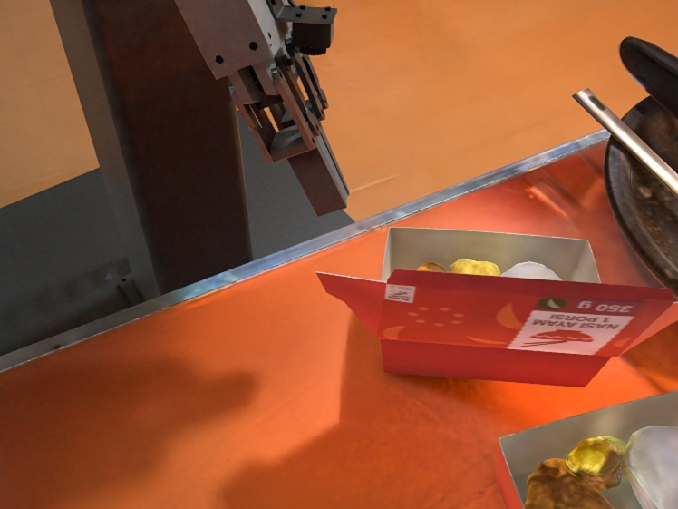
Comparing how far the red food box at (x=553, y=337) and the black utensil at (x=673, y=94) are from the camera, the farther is the black utensil.
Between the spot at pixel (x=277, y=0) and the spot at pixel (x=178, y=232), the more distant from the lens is the spot at pixel (x=178, y=232).
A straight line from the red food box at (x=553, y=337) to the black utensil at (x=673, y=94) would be 32.3 cm long.
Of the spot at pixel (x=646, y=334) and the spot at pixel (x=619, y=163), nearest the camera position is the spot at pixel (x=646, y=334).
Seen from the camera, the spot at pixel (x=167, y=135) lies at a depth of 80.3 cm.
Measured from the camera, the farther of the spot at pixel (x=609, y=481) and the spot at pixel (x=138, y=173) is the spot at pixel (x=138, y=173).
